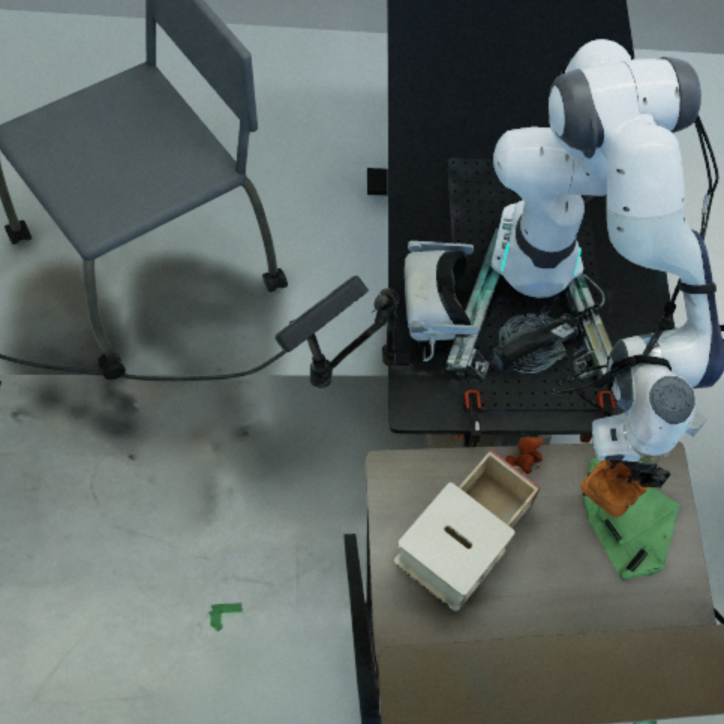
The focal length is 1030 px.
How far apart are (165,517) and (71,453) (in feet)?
0.97

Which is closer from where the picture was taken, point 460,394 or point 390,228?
point 460,394

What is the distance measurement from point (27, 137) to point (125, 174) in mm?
243

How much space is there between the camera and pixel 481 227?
218.0 cm

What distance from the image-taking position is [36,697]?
7.962 ft

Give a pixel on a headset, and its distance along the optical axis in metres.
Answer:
[430, 311], 1.920 metres

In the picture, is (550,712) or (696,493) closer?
(550,712)

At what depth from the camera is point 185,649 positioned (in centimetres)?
248.1

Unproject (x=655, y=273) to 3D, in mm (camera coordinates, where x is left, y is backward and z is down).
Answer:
(-623, -2152, -190)

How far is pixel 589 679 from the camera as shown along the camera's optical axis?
5.384 ft

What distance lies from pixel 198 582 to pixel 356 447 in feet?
1.71

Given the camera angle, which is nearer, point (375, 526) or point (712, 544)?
point (375, 526)

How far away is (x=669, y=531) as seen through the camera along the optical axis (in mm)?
1893

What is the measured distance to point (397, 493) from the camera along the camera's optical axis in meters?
1.92

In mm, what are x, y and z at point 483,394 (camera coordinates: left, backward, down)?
(-236, -1999, 64)

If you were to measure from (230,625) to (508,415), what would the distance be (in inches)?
37.37

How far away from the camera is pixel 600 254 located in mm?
2171

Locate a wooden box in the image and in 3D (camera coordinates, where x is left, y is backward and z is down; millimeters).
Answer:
(475, 535), at (-196, -1770, 301)

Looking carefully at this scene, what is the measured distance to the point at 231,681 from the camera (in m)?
2.45
